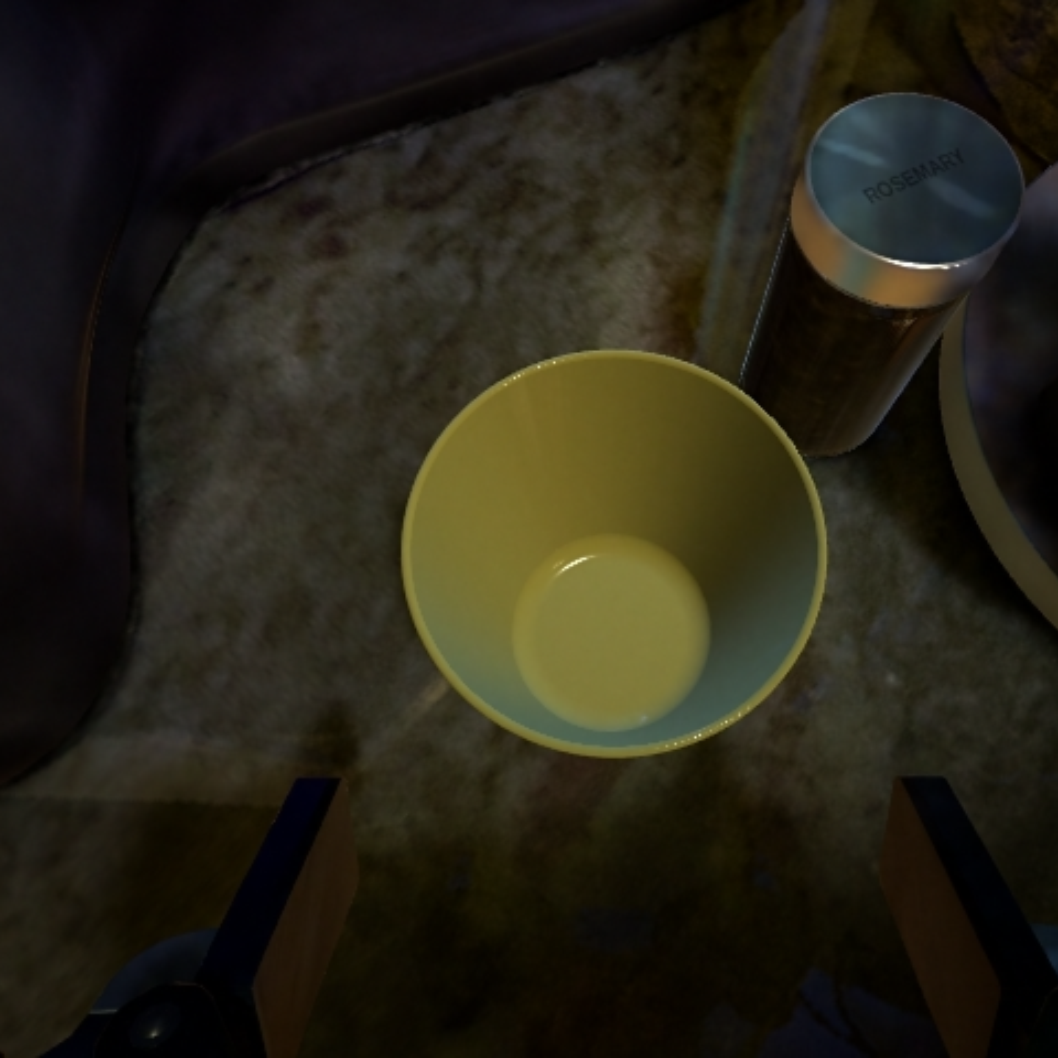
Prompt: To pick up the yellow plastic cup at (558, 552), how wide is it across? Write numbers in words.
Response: Eight centimetres

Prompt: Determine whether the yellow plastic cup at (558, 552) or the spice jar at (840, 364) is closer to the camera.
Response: The spice jar

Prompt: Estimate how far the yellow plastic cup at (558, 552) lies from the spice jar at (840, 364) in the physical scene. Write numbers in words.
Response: Nine centimetres

